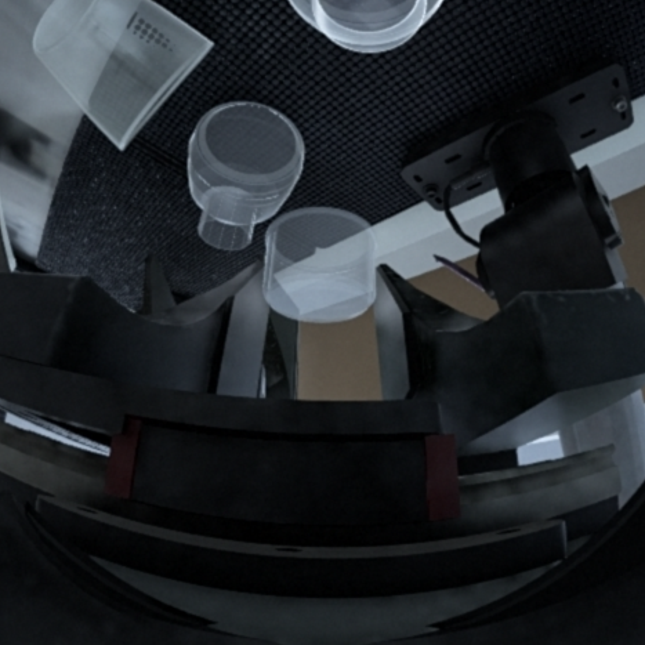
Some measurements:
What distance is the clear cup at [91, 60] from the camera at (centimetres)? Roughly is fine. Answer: Roughly 13 cm from the viewpoint.
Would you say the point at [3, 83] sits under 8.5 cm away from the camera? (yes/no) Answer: No.
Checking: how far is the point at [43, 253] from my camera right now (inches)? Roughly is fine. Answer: Depth: 20 in.
